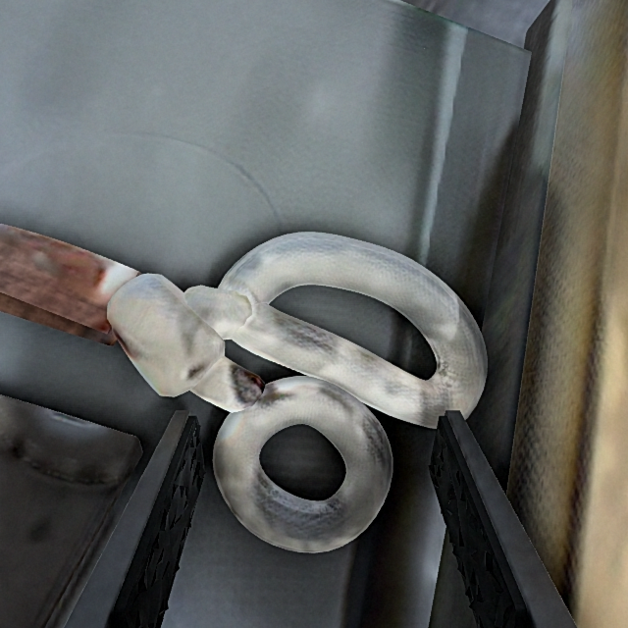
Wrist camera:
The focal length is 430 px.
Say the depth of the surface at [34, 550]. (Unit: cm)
11.8 cm
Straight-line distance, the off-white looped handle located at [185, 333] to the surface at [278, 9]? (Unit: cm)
12.1 cm
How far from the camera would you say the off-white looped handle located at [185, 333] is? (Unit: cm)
11.2 cm
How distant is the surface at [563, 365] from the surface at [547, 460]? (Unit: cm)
2.3 cm
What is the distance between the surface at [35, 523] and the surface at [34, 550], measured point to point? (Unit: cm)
0.8 cm
